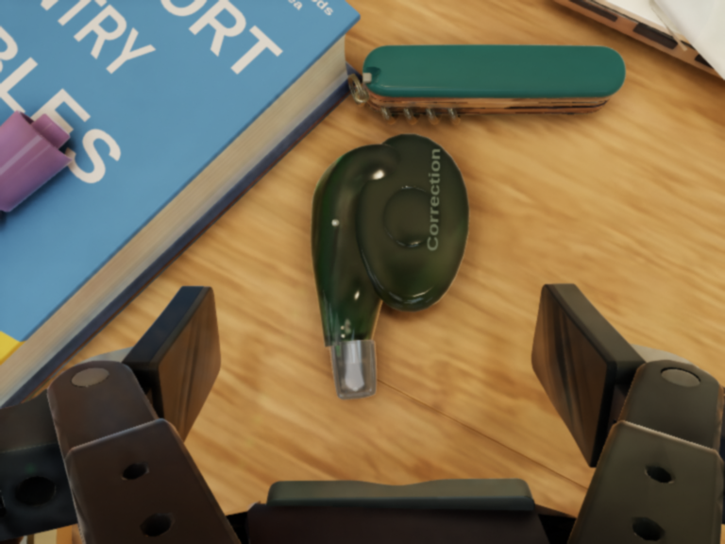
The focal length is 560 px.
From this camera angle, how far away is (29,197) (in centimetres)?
16.2

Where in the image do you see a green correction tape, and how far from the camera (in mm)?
[380, 234], 176 mm

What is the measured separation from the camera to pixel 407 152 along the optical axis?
182 millimetres

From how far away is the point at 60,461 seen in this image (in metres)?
0.080

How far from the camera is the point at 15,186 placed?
0.153 metres

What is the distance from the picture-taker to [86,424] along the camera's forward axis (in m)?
0.073

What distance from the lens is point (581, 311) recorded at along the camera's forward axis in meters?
0.110

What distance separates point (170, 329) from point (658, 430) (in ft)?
0.265

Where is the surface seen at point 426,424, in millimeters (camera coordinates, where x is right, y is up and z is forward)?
(21, -51, 188)

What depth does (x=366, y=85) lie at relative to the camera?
0.616 feet

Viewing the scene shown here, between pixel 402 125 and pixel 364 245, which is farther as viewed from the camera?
pixel 402 125

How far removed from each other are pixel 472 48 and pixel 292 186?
3.03 inches

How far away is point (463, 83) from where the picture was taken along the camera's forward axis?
185mm

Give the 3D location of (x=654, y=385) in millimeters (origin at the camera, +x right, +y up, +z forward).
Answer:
(42, -17, 81)

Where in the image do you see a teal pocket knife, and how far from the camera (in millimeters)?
[499, 77], 185 millimeters

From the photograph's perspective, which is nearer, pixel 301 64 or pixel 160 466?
pixel 160 466

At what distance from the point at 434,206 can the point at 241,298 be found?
0.073 meters

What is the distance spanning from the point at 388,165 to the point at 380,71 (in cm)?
3.2

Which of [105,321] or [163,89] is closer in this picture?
[163,89]
